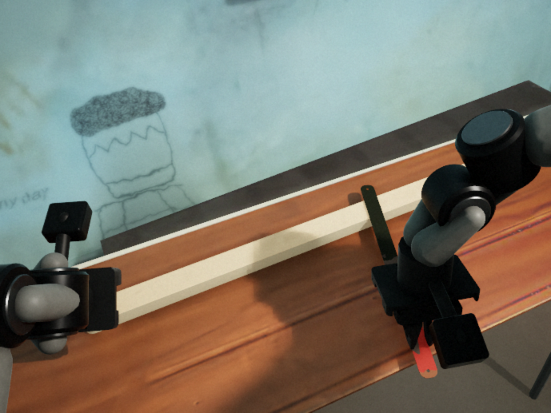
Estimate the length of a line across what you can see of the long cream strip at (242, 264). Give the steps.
Physical size: about 3.9 cm
Opposite edges: (235, 248), (246, 274)
Apparent size = sqrt((246 - 235)^2 + (274 - 248)^2) = 28 px
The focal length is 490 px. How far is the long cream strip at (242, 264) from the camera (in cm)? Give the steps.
Depth = focal length * physical size / apparent size = 490 * 3.9 / 28 = 68.2 cm
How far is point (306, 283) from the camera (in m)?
0.666
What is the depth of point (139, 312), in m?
0.629
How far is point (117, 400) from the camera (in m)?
0.563
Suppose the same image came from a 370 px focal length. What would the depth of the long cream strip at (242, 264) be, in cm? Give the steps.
Depth = focal length * physical size / apparent size = 370 * 3.9 / 28 = 51.5 cm
